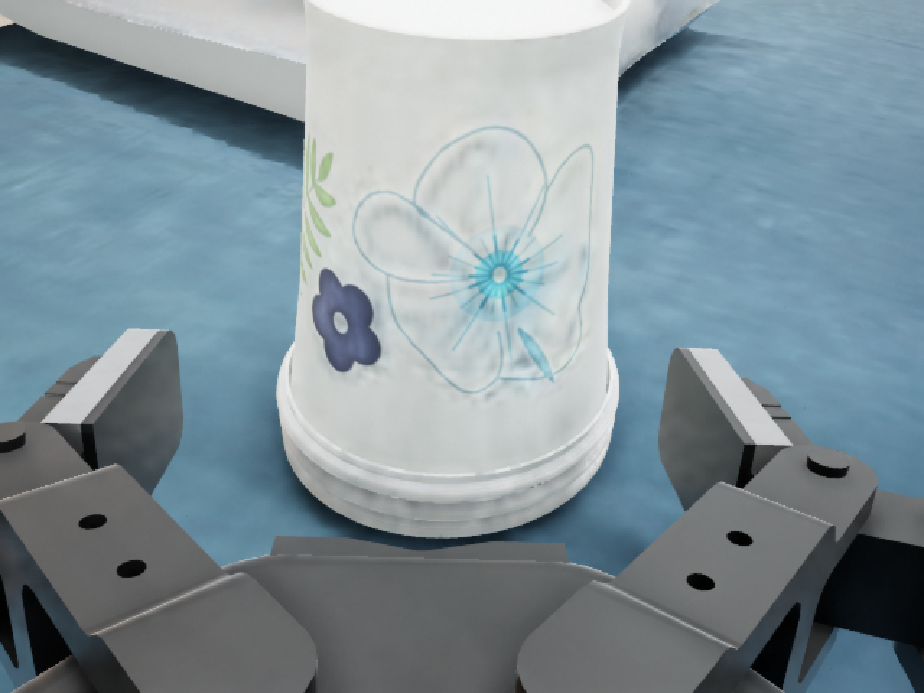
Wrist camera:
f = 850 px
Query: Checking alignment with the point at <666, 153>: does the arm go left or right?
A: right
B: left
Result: A: right
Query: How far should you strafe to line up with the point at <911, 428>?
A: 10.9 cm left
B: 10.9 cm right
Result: B: 10.9 cm right
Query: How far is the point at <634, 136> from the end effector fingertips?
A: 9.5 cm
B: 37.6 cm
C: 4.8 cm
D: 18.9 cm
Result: D: 18.9 cm
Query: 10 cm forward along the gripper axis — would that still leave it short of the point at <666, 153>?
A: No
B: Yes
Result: B: Yes
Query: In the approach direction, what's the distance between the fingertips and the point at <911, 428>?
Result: 2.7 cm
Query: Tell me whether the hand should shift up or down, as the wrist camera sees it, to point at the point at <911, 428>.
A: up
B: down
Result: B: down
